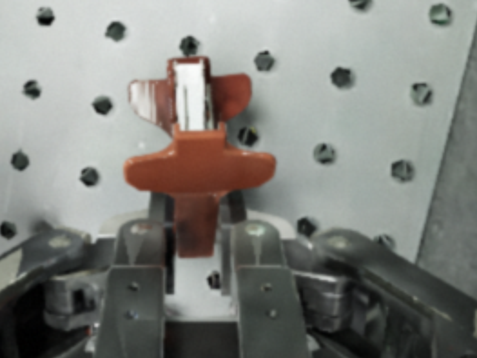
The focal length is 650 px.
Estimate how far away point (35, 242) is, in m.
0.151
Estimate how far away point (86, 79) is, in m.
0.222
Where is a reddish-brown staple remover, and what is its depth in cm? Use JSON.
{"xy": [187, 179], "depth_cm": 16.5}
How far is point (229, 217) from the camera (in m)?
0.168
